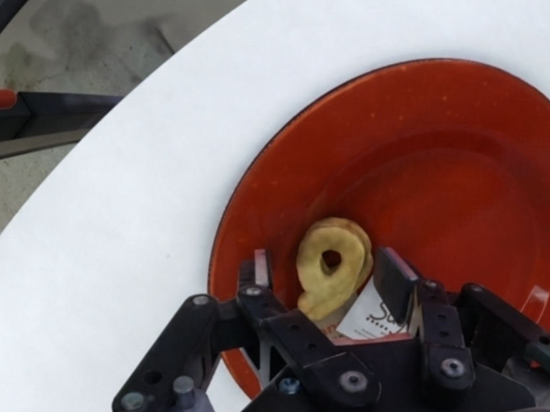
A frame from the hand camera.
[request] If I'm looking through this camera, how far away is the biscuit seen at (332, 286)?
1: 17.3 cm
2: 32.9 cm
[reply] 1: 17.3 cm
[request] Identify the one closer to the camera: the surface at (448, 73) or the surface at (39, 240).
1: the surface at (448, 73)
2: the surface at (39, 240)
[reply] 1: the surface at (448, 73)
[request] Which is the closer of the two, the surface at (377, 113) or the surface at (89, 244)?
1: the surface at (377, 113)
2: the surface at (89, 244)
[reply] 1: the surface at (377, 113)
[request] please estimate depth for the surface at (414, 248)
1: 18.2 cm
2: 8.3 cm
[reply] 1: 18.2 cm
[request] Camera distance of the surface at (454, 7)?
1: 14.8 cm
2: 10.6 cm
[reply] 1: 14.8 cm
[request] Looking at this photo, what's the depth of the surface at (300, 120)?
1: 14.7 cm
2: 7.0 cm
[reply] 1: 14.7 cm
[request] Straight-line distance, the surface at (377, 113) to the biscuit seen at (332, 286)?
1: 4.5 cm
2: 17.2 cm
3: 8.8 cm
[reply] 3: 8.8 cm
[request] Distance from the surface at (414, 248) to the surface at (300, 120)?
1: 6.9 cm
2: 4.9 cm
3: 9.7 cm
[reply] 3: 9.7 cm
